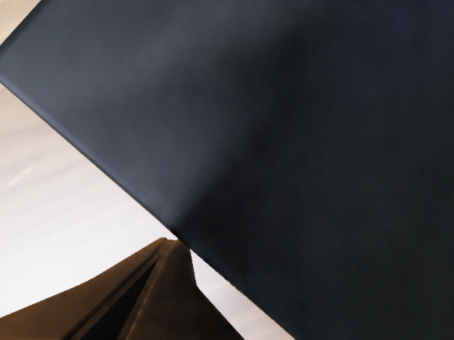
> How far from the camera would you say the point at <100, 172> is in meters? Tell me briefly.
Approximately 0.196 m.
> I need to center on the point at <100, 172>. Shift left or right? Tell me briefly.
Left, judging by the image.
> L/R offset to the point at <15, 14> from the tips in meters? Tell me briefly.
Close to 0.063 m left.
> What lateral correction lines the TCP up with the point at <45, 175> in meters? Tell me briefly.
Approximately 0.052 m left.
